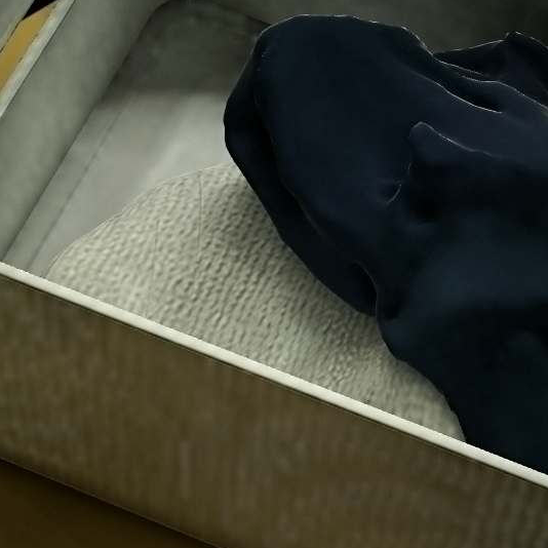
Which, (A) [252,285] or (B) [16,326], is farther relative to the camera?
(A) [252,285]

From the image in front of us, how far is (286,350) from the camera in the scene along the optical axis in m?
1.019

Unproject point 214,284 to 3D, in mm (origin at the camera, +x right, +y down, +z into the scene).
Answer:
(-25, 5, 1033)

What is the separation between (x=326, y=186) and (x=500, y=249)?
2.98 inches

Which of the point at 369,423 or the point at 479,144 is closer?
the point at 369,423

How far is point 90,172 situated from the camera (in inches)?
43.60

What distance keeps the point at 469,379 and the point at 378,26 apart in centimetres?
15.2

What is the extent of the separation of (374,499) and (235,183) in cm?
19.7

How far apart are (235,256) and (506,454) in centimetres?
15.0

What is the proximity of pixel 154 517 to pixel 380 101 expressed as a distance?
0.197 metres

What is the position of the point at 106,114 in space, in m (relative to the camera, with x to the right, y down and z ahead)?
(-0.078, -0.075, 1.129)

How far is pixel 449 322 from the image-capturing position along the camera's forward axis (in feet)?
3.143

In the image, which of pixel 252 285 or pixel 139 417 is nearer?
pixel 139 417

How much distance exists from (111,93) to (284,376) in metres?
0.306

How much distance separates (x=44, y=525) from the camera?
39.76 inches

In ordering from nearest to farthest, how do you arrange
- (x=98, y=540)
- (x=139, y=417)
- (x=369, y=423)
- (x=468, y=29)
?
(x=369, y=423) → (x=139, y=417) → (x=98, y=540) → (x=468, y=29)

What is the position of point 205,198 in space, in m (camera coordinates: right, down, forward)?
(-0.030, -0.033, 1.051)

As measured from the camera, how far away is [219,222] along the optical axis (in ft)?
3.420

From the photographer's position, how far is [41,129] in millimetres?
1071

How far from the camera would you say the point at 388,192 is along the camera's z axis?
978 millimetres

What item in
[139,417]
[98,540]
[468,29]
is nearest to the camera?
[139,417]

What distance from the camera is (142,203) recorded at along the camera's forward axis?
1.067 meters

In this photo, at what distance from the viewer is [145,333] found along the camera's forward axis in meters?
0.876
